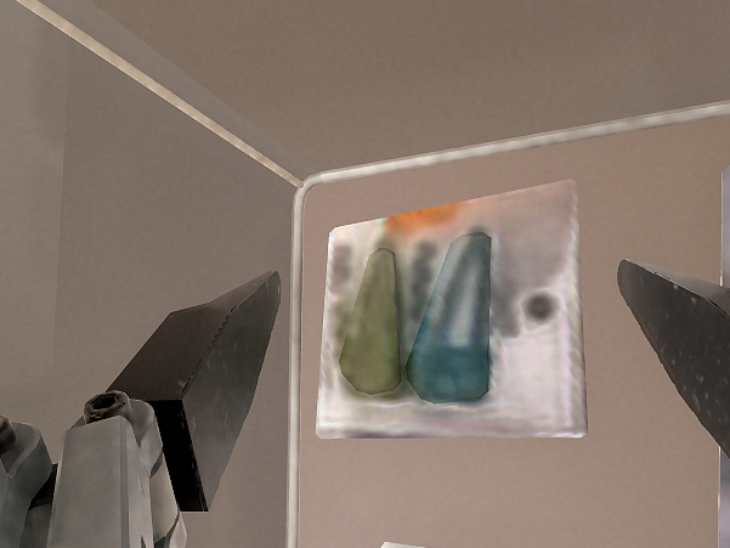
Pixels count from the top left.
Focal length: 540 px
A straight line from point (169, 407) to the hair clip card at (482, 281) would be 0.084m long.
The distance between the camera and the hair clip card at (482, 281) comes out to 0.134m.
In this image, the depth of point (435, 320) is roughly 0.138m.
